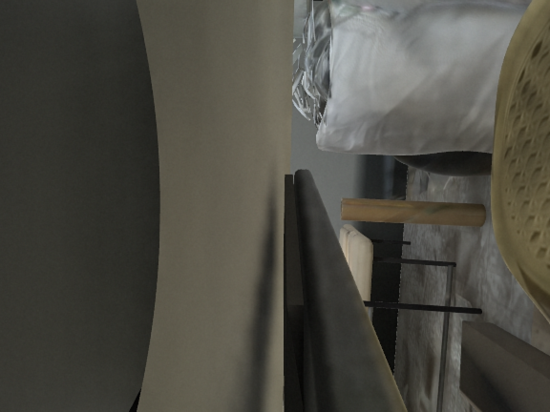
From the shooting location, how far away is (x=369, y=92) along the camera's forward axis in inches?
28.21

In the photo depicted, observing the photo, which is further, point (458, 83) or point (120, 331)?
point (458, 83)

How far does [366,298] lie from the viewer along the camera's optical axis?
1.508 meters

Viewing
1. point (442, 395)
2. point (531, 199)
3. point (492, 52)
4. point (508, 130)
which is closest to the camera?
point (531, 199)

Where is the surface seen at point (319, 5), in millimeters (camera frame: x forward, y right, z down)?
(839, 108, -483)

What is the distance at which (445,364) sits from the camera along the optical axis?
1.537 meters

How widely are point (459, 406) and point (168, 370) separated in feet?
5.863

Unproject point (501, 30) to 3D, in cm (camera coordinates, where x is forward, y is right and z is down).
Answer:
(63.1, 42.0, -32.4)

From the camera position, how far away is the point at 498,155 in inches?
15.05

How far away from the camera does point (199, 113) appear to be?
0.023m

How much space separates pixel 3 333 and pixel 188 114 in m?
0.014

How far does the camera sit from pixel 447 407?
60.33 inches

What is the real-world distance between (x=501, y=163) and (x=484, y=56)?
38.2cm

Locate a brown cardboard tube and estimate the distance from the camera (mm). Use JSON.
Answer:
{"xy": [462, 217], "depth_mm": 1295}

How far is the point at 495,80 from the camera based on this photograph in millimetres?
647

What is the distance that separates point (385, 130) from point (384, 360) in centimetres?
77.3

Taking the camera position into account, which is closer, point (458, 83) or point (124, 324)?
point (124, 324)

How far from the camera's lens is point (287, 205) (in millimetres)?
69
